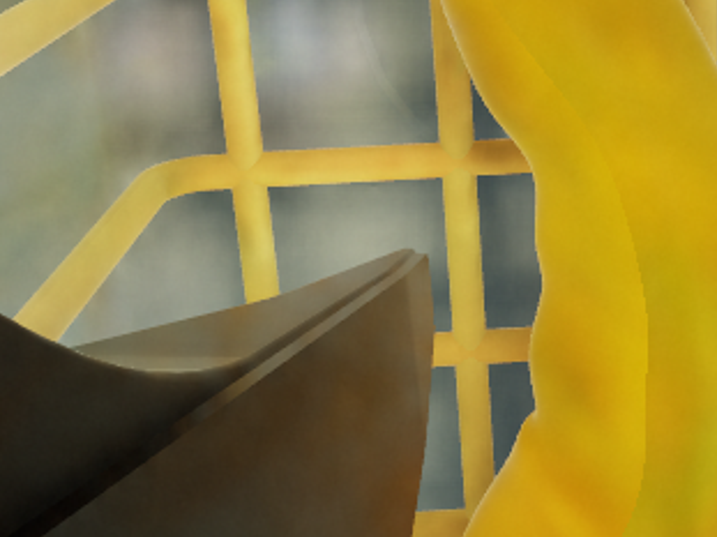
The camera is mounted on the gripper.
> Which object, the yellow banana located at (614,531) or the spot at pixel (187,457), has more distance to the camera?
The yellow banana located at (614,531)
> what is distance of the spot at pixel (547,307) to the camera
Approximately 5.5in
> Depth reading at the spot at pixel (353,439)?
Approximately 3.5in
